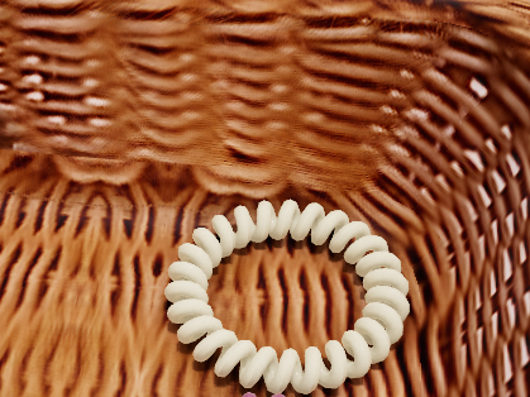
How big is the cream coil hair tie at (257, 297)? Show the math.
Physical span ≈ 5.5 cm
Endpoints: (165, 297), (405, 297)
Apparent span = 405 − 165 = 240 px
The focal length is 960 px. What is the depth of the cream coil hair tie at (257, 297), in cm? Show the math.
Distance from the camera = focal length × physical span / apparent span = 960 × 5.5 / 240 = 22.0 cm
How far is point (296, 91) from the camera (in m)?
0.23
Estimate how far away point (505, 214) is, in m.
0.21
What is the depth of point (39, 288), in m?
0.23
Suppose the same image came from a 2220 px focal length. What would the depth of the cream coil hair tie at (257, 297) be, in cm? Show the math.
Distance from the camera = focal length × physical span / apparent span = 2220 × 5.5 / 240 = 50.9 cm
